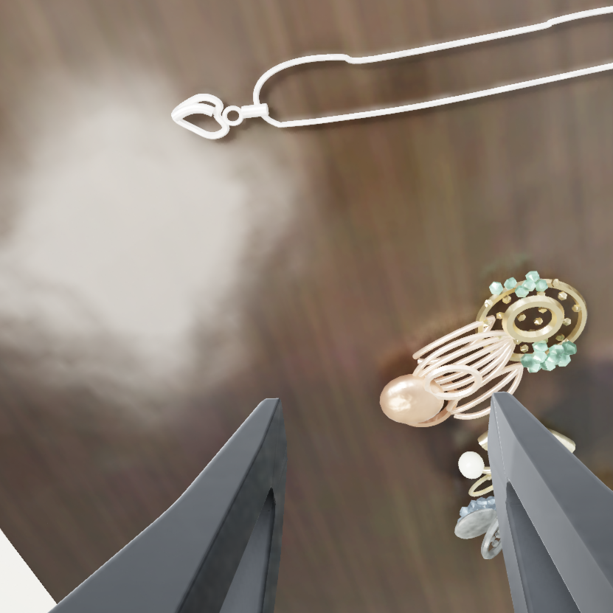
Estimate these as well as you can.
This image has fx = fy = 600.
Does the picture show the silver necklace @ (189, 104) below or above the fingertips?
above
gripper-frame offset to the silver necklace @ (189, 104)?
left 4.2 cm, up 4.5 cm, forward 4.8 cm
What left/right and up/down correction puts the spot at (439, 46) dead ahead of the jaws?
right 1.2 cm, up 5.6 cm
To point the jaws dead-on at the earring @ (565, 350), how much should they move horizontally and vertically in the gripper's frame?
right 4.9 cm, down 2.0 cm
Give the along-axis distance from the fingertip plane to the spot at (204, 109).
4.7 cm
